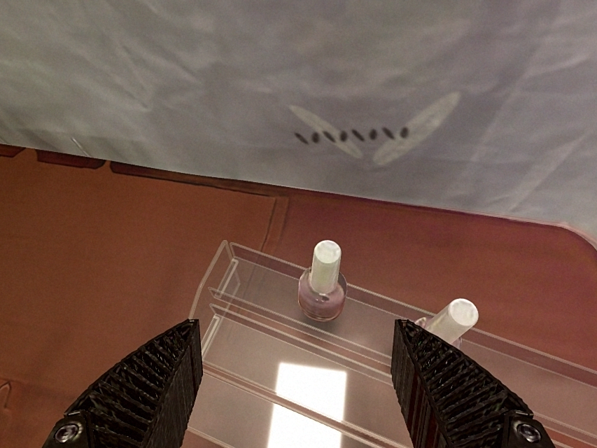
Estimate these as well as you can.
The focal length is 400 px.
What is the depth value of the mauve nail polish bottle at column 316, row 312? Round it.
11 inches.
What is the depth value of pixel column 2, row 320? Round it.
14 inches.
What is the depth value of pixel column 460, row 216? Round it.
16 inches.
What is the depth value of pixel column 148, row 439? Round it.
4 inches.
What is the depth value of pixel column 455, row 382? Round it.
5 inches.
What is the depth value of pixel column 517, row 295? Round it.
14 inches.
